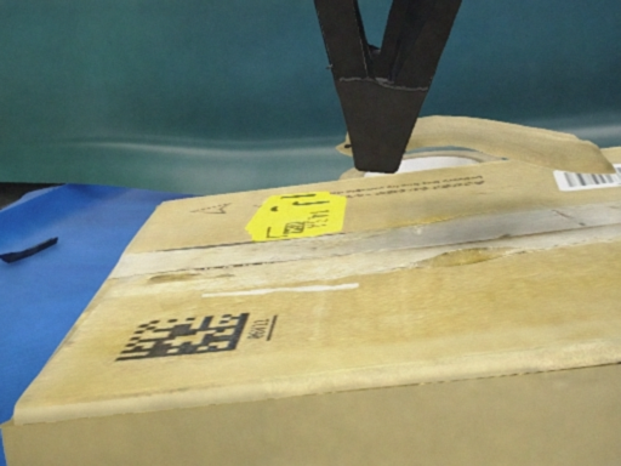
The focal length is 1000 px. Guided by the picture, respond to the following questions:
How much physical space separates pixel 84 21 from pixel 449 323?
0.76 meters

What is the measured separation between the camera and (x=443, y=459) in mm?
216

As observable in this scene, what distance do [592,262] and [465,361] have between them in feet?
0.24

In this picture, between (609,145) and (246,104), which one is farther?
(246,104)

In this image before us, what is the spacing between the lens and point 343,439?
0.22 m

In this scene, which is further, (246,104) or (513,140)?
(246,104)

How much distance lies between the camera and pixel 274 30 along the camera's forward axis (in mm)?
849

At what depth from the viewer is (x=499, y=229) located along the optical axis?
32.3 cm

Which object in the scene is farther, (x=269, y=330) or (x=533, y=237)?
(x=533, y=237)

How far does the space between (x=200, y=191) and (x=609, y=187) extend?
0.57 metres

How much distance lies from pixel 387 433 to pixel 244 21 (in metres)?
0.69

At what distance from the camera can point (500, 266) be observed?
0.28 metres

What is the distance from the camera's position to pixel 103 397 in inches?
8.70

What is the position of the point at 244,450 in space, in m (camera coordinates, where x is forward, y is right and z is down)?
(0.219, -0.015, 0.048)

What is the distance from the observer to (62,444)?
221 millimetres

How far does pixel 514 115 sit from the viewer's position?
0.78 meters

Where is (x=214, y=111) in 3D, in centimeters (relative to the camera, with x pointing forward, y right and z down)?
(89.0, -8.6, -10.9)
